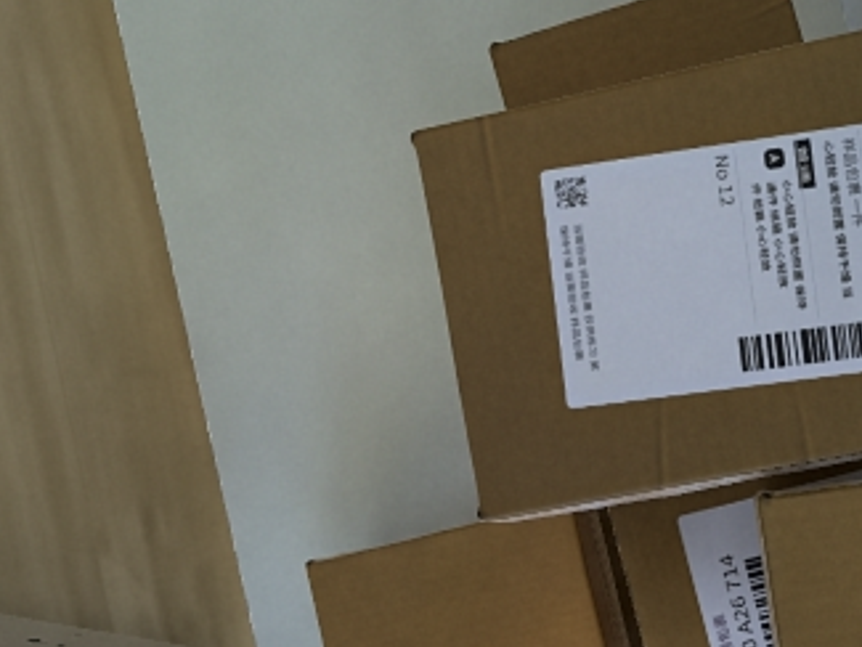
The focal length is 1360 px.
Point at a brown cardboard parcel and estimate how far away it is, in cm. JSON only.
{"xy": [680, 218], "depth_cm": 42.6}
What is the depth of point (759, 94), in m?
0.42
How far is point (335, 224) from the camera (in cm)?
75.4
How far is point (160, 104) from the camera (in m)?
0.77
